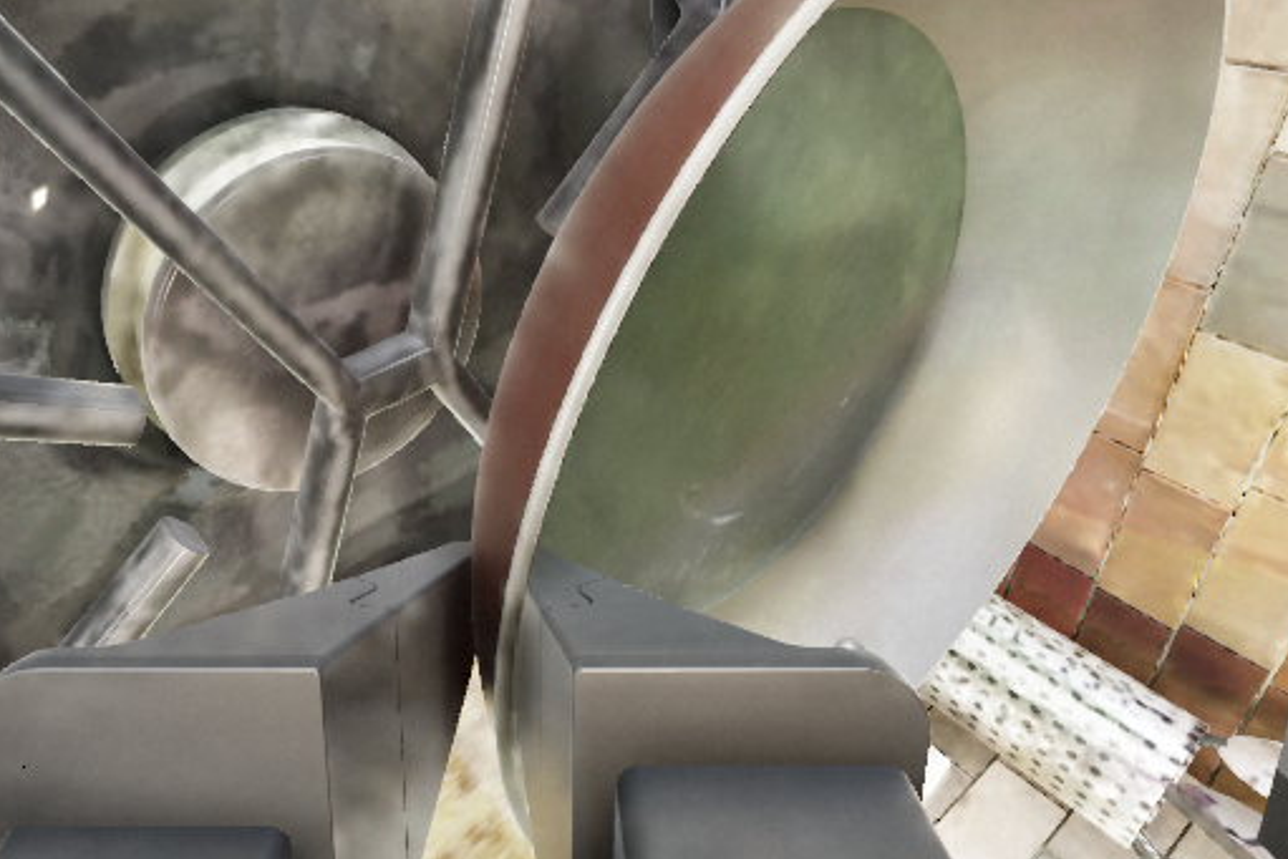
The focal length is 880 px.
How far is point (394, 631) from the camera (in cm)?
9.0
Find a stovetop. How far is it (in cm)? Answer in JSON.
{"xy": [457, 235], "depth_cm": 18.1}
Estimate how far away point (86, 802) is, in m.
0.07
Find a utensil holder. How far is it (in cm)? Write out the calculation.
Position in the image: (999, 676)
Opposite edges: (1023, 770), (1103, 660)
Size in pixels = sqrt((1103 - 1023)**2 + (770 - 660)**2) = 136 px
True size ~ 8.1 cm
Distance from the camera = focal length * true size / size in pixels = 880 * 8.1 / 136 = 52.4 cm
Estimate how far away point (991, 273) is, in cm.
22.9
